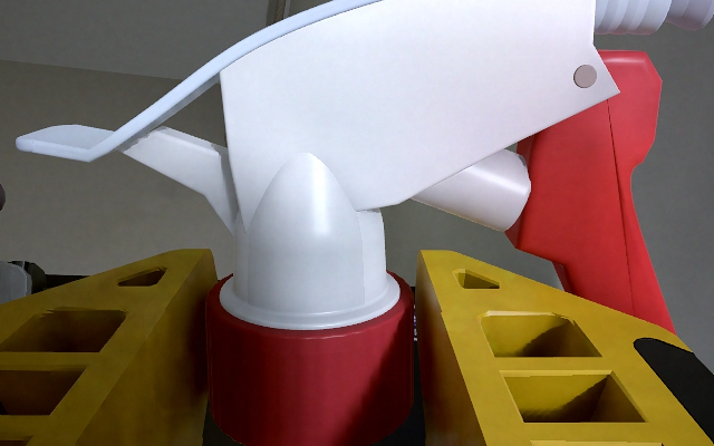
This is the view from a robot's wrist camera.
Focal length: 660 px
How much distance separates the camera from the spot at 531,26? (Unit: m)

It's 0.078 metres away.

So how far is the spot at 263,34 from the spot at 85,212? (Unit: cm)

Looks like 178.4 centimetres.

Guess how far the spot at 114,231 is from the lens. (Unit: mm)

The camera is 1693 millimetres from the spot at 114,231.

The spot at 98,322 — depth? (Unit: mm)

About 81 millimetres from the camera.

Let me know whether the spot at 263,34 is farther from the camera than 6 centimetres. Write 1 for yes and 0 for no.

1

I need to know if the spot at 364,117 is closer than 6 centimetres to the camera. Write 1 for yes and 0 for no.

0

